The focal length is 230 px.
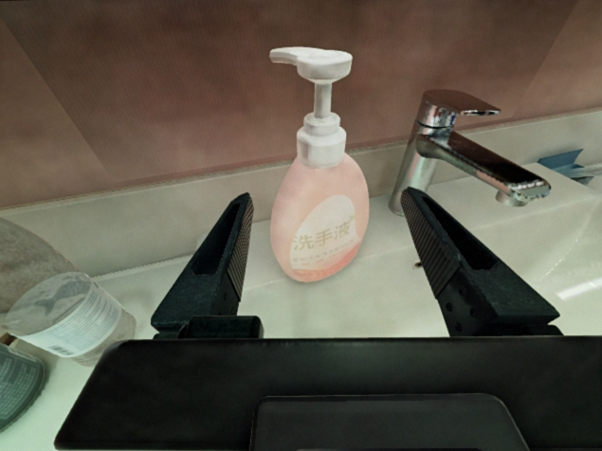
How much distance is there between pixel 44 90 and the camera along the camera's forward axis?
0.670 feet

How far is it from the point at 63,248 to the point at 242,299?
24.7 centimetres

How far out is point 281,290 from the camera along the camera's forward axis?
0.871ft

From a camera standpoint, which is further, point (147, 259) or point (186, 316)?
point (147, 259)

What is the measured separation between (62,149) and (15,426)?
0.273 metres

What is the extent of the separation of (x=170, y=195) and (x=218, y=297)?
26.5 cm

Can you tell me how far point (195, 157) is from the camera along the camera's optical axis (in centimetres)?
27.9

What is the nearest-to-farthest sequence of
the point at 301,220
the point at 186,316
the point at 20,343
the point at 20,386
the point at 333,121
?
the point at 186,316
the point at 333,121
the point at 301,220
the point at 20,386
the point at 20,343

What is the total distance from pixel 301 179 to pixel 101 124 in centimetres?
21.8

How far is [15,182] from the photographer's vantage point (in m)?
0.244

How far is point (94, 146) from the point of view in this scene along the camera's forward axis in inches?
9.54

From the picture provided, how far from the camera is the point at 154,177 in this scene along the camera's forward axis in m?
0.281

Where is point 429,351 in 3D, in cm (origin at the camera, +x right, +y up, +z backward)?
(2.3, -2.2, -4.1)

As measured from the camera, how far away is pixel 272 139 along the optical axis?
291 millimetres

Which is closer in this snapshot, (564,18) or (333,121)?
(333,121)

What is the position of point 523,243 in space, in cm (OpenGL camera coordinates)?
(32.3, -2.5, -34.0)

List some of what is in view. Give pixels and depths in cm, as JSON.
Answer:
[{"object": "blue-grey open box", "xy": [559, 163], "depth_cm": 45.1}, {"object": "pink soap pump bottle", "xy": [304, 228], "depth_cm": 19.4}, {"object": "chrome faucet", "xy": [506, 174], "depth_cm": 18.9}]

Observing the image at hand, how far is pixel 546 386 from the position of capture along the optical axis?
37 millimetres
